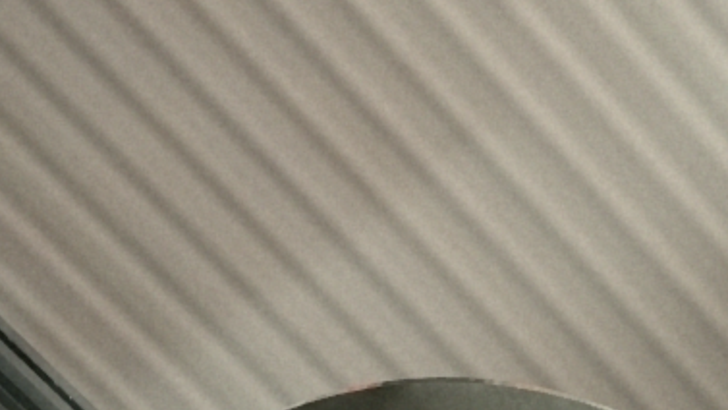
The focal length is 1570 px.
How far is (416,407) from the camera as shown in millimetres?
149

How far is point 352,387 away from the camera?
0.151 metres

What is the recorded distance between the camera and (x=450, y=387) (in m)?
0.148

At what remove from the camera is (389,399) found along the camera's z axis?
14.9 cm

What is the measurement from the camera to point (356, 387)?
0.150 meters

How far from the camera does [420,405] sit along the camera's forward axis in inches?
5.85
